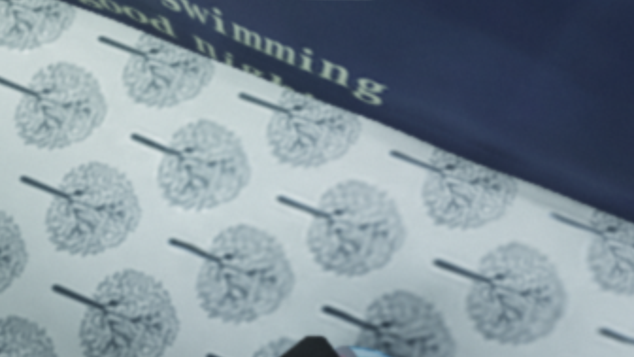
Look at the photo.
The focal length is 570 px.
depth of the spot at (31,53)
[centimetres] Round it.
33 centimeters.
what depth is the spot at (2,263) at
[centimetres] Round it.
31 centimeters.
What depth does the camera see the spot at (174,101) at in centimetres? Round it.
32 centimeters.
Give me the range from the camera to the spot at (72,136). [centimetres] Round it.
32 centimeters.
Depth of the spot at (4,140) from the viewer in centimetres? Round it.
32 centimeters.
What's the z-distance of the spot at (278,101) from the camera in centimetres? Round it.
32 centimeters.
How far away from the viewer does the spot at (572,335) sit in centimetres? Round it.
28 centimeters.
